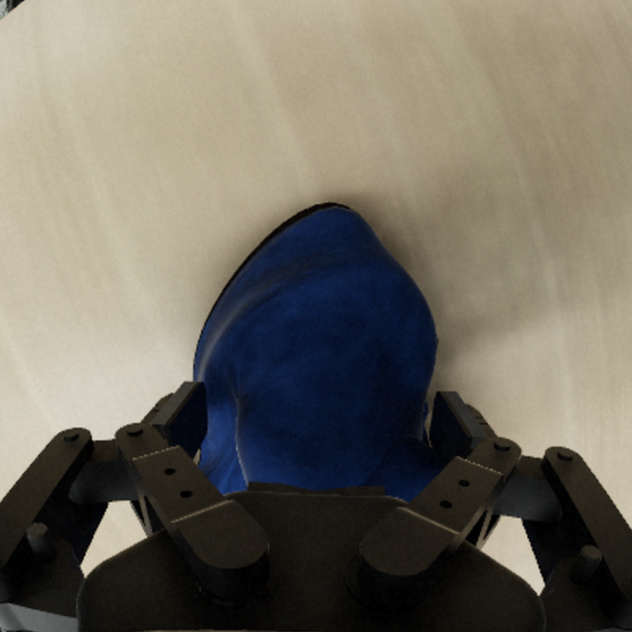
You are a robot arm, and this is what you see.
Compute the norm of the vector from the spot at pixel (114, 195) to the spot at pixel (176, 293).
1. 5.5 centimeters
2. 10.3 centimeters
1

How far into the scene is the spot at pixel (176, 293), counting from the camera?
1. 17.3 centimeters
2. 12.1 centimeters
1

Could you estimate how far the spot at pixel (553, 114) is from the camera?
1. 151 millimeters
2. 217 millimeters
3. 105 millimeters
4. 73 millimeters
1

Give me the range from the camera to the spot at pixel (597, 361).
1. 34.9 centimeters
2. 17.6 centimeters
2

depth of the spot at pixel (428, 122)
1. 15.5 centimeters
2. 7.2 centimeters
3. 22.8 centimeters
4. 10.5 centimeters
1

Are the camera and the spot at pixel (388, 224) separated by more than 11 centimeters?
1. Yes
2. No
1

